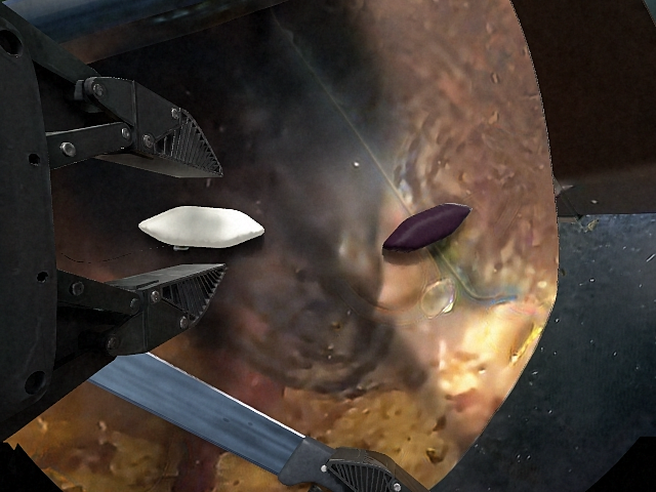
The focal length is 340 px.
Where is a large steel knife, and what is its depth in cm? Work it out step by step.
Position in the image: (291, 451)
Edges: (216, 444), (238, 400)
Span in the image = √((238 - 216)² + (444 - 400)²) = 49 px
Actual span ≈ 3.4 cm
Distance from the camera = focal length · actual span / span in the image = 340 · 3.4 / 49 = 23.6 cm
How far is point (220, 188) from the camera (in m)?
0.227
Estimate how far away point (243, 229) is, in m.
0.215
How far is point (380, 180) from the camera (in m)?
0.252
